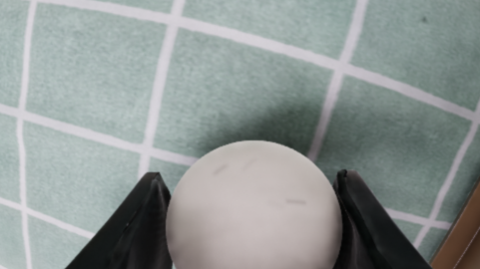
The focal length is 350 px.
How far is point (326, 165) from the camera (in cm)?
10.5
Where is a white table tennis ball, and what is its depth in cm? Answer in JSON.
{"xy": [238, 229], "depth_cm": 6.1}
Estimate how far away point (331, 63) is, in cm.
9.4
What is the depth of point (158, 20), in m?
0.09
